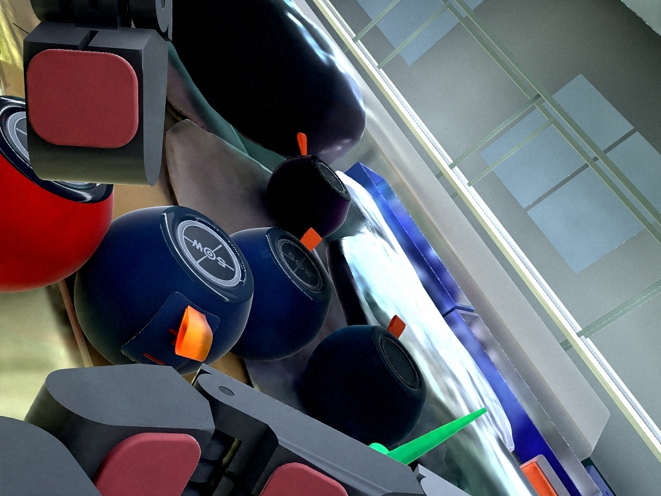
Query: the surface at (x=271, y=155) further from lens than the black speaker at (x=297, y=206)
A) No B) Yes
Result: B
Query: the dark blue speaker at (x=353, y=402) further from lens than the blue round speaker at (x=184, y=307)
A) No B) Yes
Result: B
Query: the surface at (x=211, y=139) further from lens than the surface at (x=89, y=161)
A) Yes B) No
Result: A
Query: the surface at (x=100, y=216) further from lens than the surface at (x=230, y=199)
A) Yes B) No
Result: B
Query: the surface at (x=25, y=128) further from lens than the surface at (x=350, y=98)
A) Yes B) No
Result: B
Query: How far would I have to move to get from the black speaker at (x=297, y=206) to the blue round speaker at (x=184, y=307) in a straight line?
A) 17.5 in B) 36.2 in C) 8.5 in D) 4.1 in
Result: A
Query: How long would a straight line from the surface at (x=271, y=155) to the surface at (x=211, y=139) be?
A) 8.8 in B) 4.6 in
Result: A
